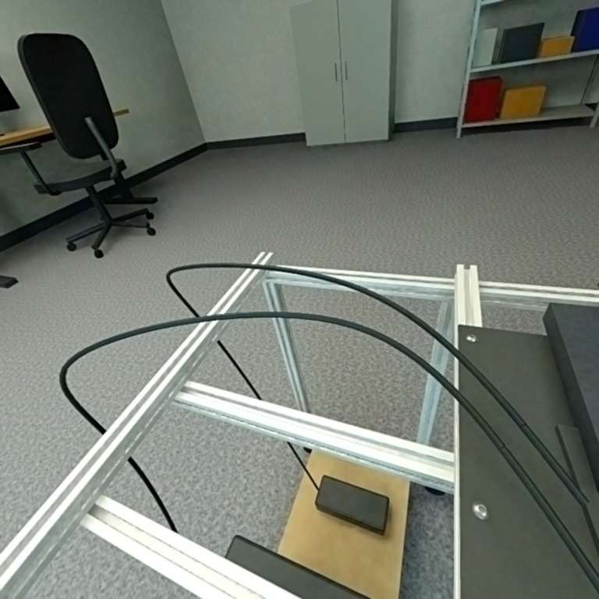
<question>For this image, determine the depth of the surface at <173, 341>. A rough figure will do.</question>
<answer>4 ft</answer>
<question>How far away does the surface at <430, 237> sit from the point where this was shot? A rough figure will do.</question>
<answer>5 ft</answer>
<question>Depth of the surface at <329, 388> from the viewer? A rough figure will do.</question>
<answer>3 ft</answer>
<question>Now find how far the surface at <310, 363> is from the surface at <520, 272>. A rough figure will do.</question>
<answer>3 ft</answer>
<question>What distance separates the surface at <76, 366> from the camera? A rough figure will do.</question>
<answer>4 ft</answer>
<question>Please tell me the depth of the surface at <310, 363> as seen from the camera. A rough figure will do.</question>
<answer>3 ft</answer>
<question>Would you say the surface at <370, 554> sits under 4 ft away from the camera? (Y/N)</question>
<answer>Y</answer>
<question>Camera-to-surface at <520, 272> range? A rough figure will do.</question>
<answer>4 ft</answer>
